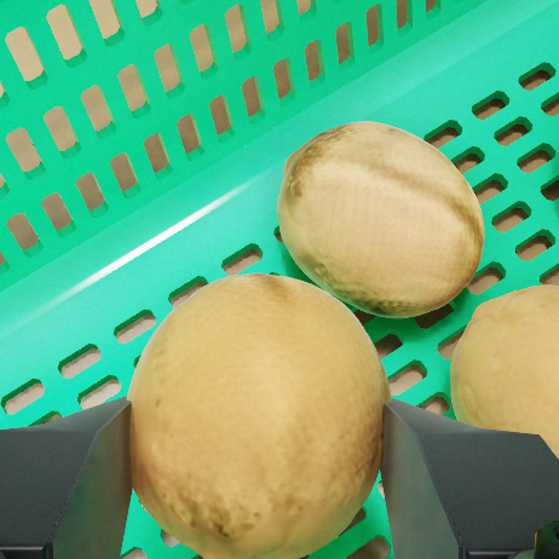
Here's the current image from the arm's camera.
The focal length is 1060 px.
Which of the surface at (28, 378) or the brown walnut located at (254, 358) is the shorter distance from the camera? the brown walnut located at (254, 358)
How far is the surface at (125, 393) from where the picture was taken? 187 millimetres
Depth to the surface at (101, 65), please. 165 millimetres
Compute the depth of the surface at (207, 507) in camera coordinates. 118 millimetres
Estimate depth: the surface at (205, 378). 118 millimetres
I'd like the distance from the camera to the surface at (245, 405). 116 millimetres
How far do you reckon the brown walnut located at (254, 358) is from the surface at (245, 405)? 5 millimetres
